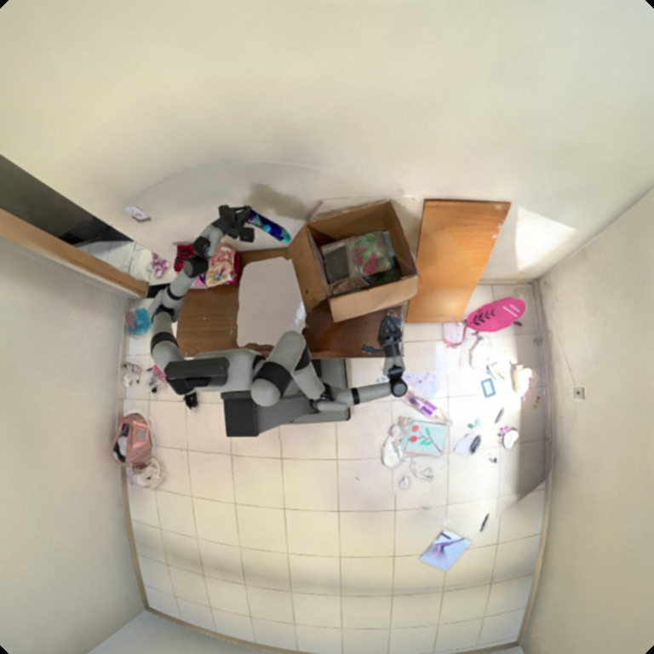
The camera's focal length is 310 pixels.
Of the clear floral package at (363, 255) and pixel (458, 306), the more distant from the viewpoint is pixel (458, 306).
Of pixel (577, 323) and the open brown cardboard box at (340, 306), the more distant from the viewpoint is pixel (577, 323).
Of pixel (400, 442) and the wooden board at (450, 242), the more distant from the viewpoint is pixel (400, 442).
